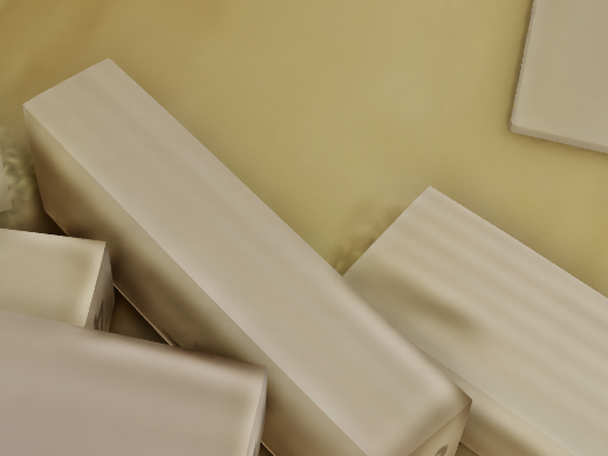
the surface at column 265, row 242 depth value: 13.4 cm
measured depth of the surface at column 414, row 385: 12.3 cm
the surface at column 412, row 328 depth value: 13.7 cm
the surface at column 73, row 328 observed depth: 11.8 cm
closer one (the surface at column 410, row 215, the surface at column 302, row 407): The surface at column 302, row 407
